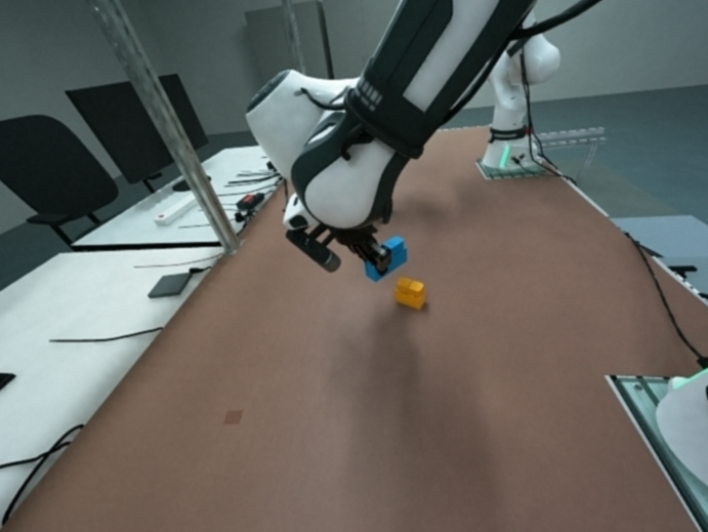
Q: Distance of the power strip near (189, 203) from the lens? In inches, please. Round it.
A: 49
Q: Estimate depth: the yellow block near (409, 290). In inches, please. Round it.
A: 23
Q: Distance of the spot at pixel (31, 447) from the lens? In inches, please. Round it.
A: 20
Q: The spot at pixel (257, 149) nearer to the lens than the spot at pixel (589, 446)?
A: No
Q: Say the depth of the spot at pixel (180, 485). In inches, please. Round it.
A: 17
Q: For this image, determine the depth of the spot at pixel (376, 480). In inches, please. Round it.
A: 15
